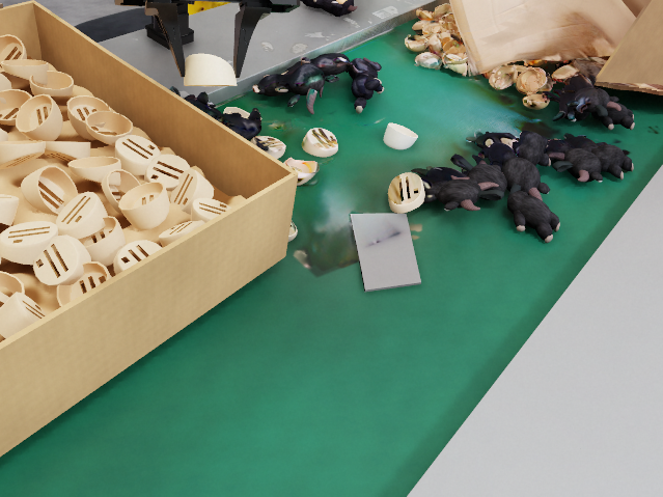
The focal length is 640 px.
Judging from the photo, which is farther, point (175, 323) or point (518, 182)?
point (518, 182)

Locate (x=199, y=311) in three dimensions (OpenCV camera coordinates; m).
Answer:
(-0.150, 0.072, 0.730)

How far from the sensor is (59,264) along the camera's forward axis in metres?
0.642

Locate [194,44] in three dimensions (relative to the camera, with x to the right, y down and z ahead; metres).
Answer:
(-0.256, -0.382, 1.200)

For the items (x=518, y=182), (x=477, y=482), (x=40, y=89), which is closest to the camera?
(x=477, y=482)

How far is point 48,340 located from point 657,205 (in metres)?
0.942

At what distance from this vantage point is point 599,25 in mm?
1269

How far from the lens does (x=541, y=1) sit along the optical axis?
1253 millimetres

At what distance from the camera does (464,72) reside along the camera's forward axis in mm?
1326

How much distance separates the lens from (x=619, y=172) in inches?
44.29

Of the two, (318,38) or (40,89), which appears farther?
(318,38)

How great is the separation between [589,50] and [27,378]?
1191mm

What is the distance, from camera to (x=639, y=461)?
0.689 m

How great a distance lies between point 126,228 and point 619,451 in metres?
0.598

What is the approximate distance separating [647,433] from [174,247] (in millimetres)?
557

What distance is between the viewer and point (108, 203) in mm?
758

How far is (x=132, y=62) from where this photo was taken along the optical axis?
111.6 cm

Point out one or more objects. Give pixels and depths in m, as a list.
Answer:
- cream slotted container (195, 68): 0.667 m
- light grey slab (380, 270): 0.871 m
- plush bull (562, 113): 1.240 m
